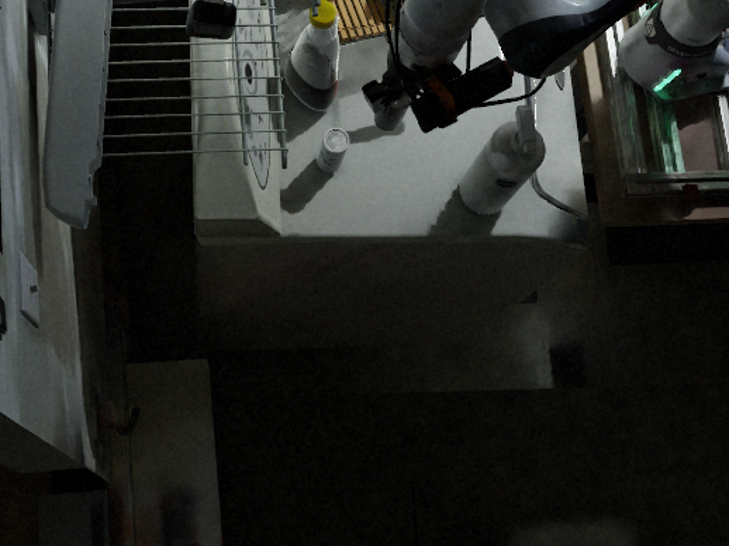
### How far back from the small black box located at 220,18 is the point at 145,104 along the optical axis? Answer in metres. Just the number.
1.65

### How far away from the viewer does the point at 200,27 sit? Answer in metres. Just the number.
0.95

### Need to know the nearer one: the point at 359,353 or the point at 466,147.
point at 466,147

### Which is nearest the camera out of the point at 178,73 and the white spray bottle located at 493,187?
white spray bottle located at 493,187

